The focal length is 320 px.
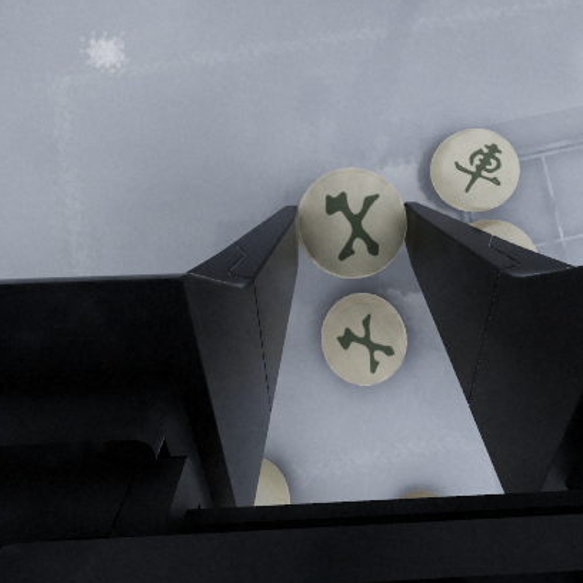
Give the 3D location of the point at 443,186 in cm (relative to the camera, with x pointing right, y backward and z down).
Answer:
(6.5, -12.2, -4.7)

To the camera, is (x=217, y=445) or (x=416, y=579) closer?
(x=416, y=579)

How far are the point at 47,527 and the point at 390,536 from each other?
33 millimetres

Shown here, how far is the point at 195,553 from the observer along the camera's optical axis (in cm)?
3.4

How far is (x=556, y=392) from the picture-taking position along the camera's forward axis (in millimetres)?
52

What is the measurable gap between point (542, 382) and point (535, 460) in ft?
0.05

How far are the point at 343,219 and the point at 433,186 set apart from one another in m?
0.06

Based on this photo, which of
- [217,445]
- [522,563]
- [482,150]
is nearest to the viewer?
[522,563]

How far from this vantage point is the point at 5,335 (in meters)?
0.04

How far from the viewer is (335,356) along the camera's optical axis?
14.8 centimetres

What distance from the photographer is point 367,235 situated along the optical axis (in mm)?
99

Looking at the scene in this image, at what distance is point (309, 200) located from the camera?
0.10m

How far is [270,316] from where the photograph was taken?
7.7 cm

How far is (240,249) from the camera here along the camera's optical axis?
7.4cm

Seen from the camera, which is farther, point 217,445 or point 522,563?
point 217,445

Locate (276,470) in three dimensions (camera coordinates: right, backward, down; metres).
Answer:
(-0.003, -0.174, 0.066)

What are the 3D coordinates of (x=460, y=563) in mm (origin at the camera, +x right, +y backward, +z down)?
(13, -30, 18)

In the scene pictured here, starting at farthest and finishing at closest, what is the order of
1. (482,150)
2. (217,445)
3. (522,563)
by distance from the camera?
(482,150) → (217,445) → (522,563)

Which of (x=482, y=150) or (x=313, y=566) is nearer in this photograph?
(x=313, y=566)

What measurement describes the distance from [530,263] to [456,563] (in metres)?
0.05

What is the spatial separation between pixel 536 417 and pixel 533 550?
0.118 feet

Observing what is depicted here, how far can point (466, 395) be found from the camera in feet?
0.27
